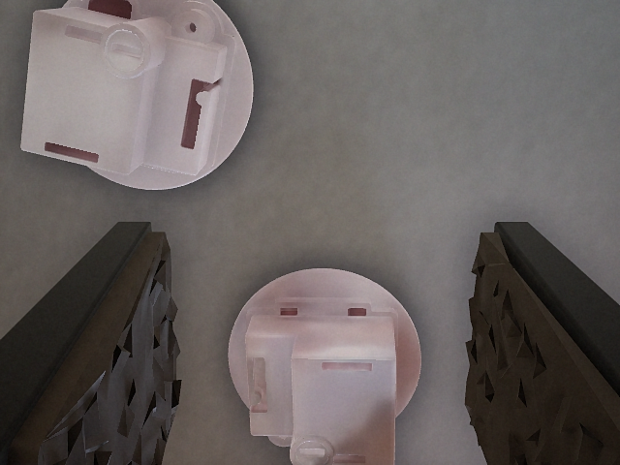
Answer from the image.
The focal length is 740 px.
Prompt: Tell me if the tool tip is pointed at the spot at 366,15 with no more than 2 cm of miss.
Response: No.

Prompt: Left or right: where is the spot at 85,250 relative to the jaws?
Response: Left.

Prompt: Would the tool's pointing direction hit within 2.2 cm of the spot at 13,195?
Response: No.

